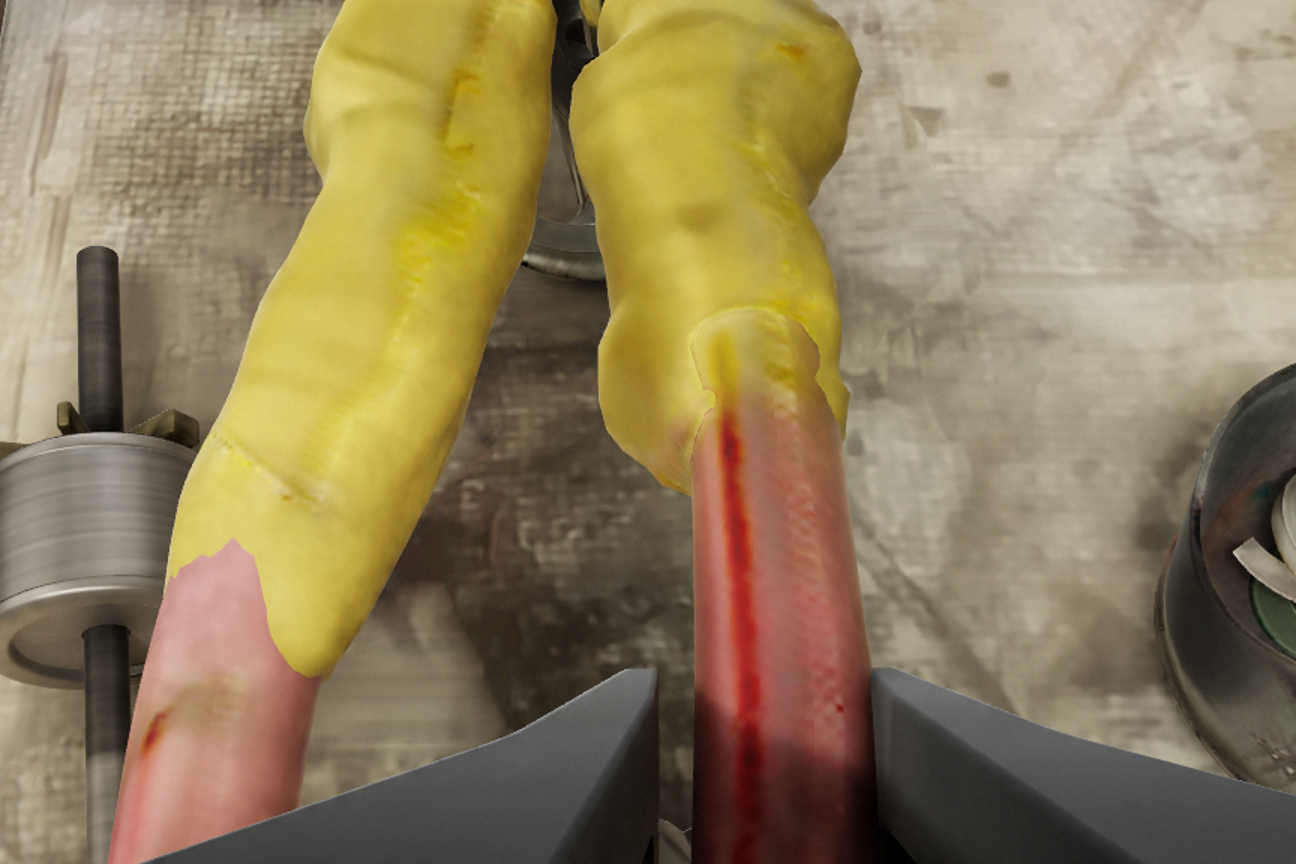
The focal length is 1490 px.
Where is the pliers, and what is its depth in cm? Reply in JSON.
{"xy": [407, 296], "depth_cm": 13.6}
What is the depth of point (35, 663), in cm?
26.3
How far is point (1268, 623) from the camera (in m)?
0.282
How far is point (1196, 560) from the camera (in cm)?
25.1
